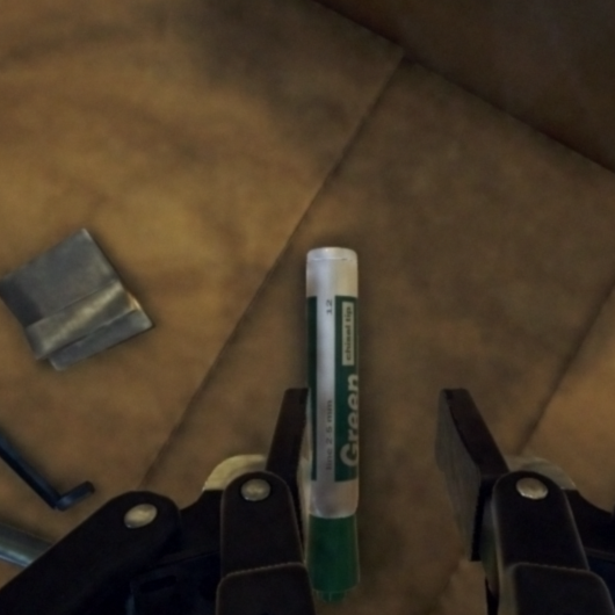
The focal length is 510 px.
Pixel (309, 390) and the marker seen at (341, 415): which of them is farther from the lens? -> marker seen at (341, 415)
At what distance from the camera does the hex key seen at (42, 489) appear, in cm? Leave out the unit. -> 18.0
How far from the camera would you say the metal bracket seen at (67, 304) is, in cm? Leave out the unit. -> 18.8
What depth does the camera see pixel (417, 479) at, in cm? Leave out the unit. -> 18.4
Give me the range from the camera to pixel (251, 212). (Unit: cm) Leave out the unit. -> 19.3
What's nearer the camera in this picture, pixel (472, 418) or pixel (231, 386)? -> pixel (472, 418)
